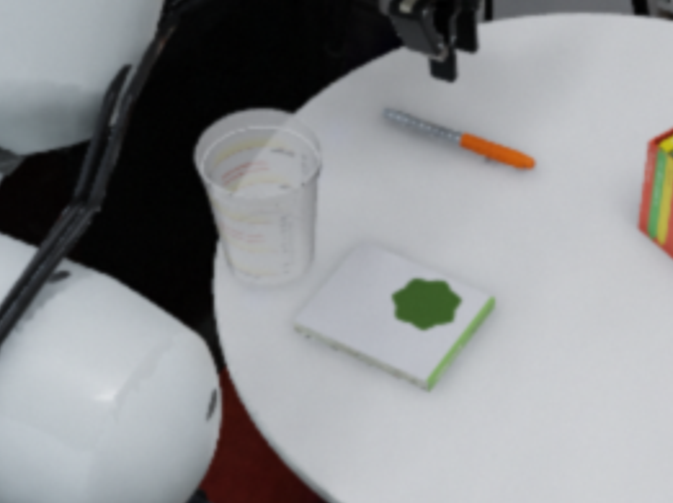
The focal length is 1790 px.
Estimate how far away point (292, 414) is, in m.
1.291
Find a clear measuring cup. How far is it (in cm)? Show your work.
Location: (282, 156)
Endpoints: (257, 108), (257, 288)
Size in the image = 288 - 108 = 180 px
Actual size ≈ 13.4 cm
Distance from the camera = focal length × actual size / size in the image = 1790 × 13.4 / 180 = 133.3 cm
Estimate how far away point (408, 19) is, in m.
1.291
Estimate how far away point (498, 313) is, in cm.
135.3
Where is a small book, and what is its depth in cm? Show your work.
Location: (382, 315)
Endpoints: (324, 282), (464, 346)
Size in the image = √((464 - 324)² + (346 - 282)²) = 154 px
Actual size ≈ 12.1 cm
Distance from the camera = focal length × actual size / size in the image = 1790 × 12.1 / 154 = 140.6 cm
